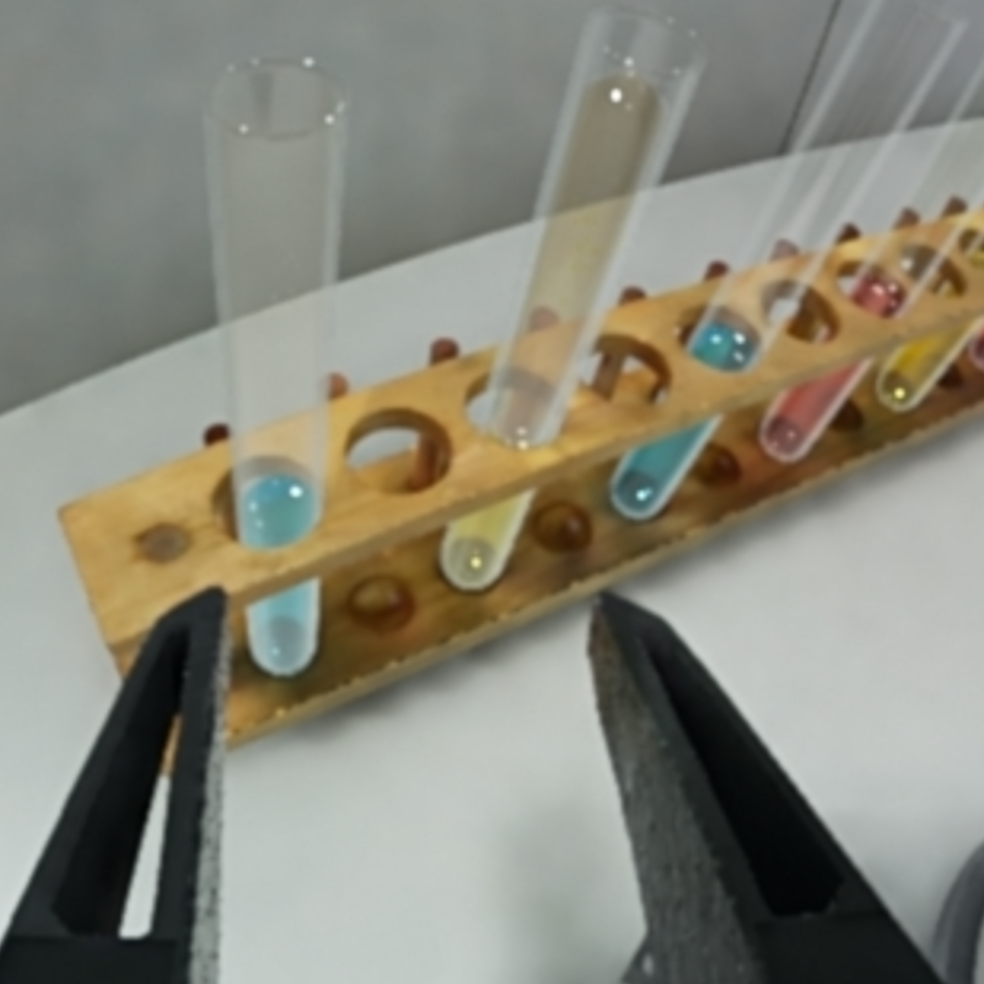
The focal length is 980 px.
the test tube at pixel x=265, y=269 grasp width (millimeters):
16
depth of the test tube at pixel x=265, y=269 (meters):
0.12
